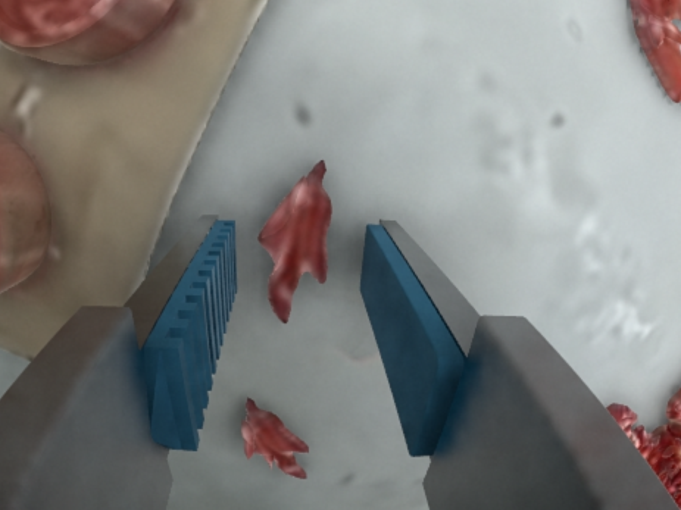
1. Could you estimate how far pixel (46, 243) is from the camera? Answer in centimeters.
7.7 cm
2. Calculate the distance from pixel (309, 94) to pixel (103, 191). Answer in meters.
0.048 m
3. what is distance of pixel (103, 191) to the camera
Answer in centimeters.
7.7 cm
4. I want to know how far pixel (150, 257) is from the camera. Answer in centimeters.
8.5 cm
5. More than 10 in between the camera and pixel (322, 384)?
nope
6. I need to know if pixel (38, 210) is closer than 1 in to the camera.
nope
